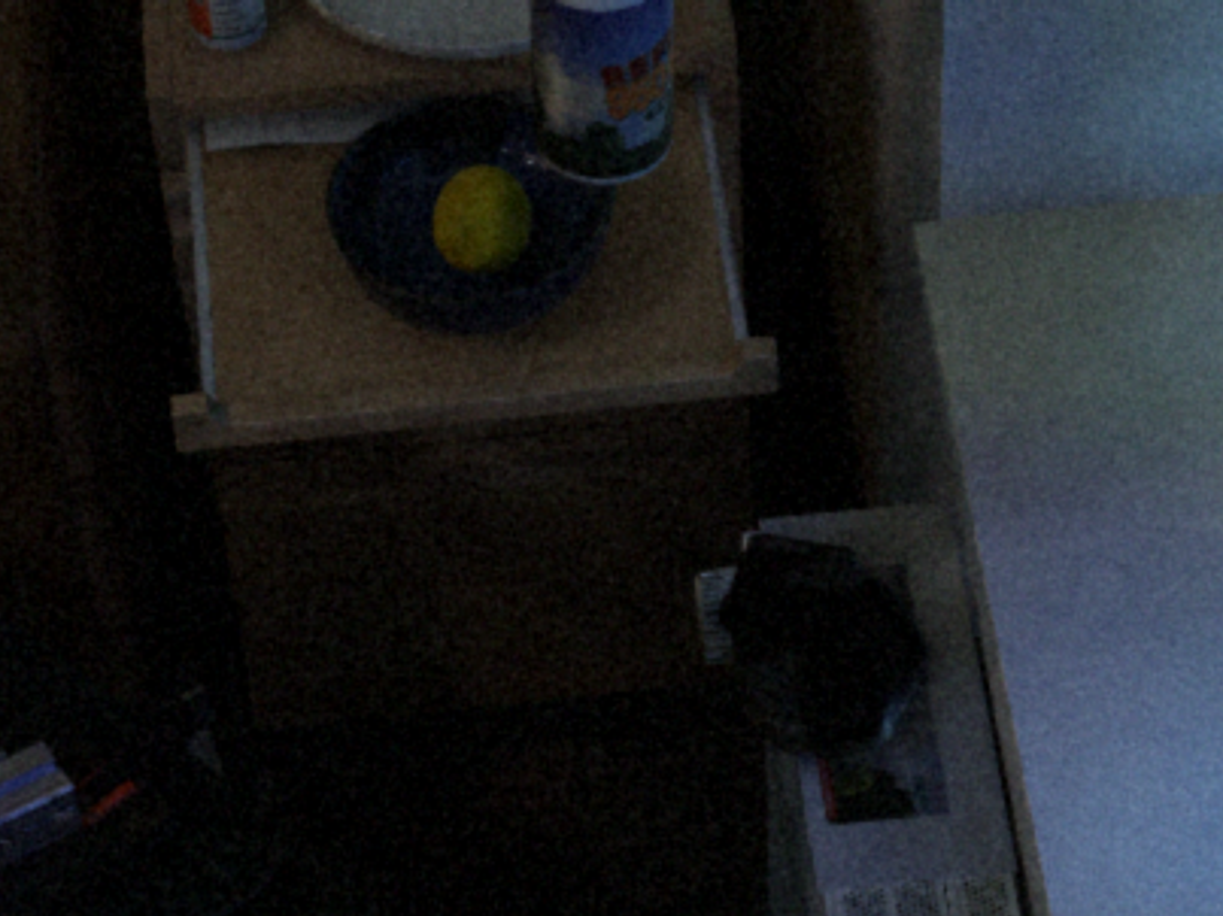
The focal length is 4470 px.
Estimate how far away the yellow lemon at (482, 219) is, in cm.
292.7
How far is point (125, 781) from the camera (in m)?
2.578
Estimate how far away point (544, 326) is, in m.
2.890
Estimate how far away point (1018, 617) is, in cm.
262.6
